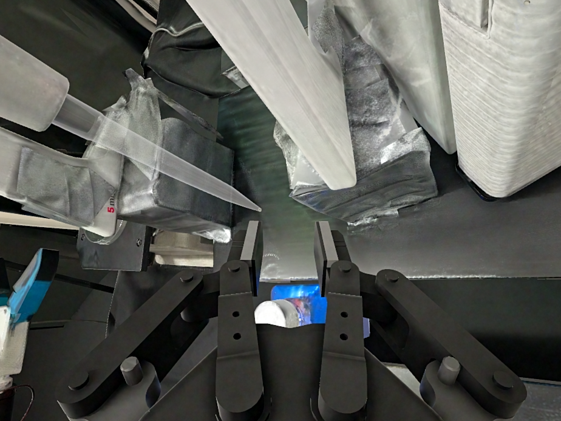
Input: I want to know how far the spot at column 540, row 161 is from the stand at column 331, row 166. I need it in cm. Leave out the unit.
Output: 11.2
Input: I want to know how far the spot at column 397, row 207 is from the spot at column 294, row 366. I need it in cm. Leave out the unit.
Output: 22.1
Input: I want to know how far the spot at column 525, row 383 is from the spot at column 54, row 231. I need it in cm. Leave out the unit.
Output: 118.5
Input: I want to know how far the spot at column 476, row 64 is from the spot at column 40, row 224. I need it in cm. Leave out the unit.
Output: 64.9
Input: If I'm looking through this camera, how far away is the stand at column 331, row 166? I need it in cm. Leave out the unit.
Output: 18.0
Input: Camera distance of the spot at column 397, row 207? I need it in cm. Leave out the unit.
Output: 28.3
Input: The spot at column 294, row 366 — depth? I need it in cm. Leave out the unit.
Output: 9.4
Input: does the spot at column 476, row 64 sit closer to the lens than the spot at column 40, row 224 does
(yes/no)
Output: yes
